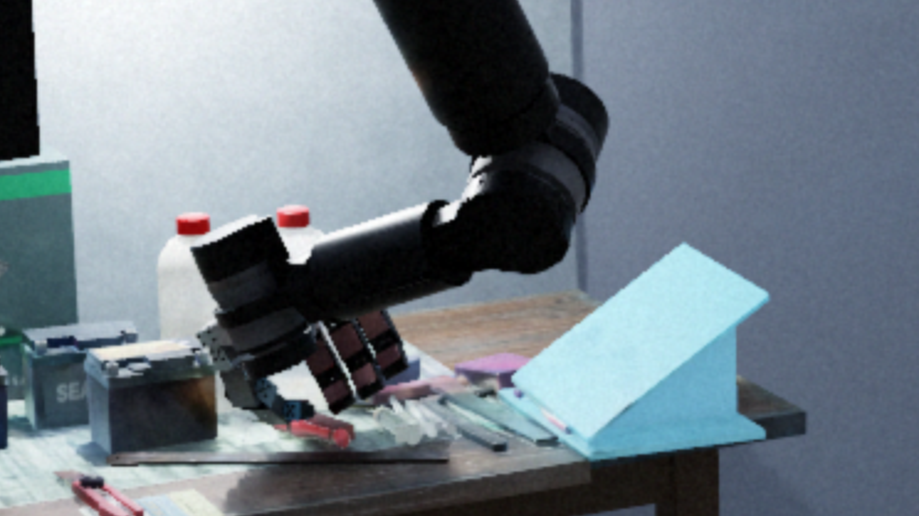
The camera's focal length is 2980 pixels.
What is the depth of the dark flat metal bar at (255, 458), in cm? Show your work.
Real size ≈ 33.4 cm
Edge pixels: (106, 460), (449, 456)
Size in pixels = √((449 - 106)² + (460 - 456)²) = 343 px
Depth = focal length · real size / size in pixels = 2980 · 33.4 / 343 = 290.2 cm
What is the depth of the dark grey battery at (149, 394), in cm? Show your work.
Real size ≈ 12.5 cm
Edge pixels: (89, 403), (214, 386)
Size in pixels = √((214 - 89)² + (403 - 386)²) = 126 px
Depth = focal length · real size / size in pixels = 2980 · 12.5 / 126 = 295.6 cm
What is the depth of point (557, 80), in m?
2.573
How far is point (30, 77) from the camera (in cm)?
220.2
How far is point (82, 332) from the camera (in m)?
3.044
